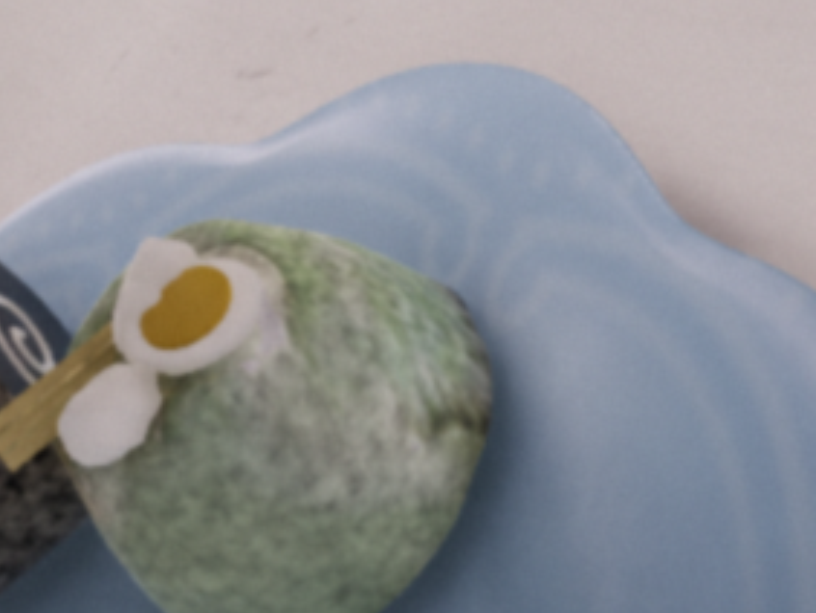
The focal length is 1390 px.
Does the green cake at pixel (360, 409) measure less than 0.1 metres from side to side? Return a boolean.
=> True
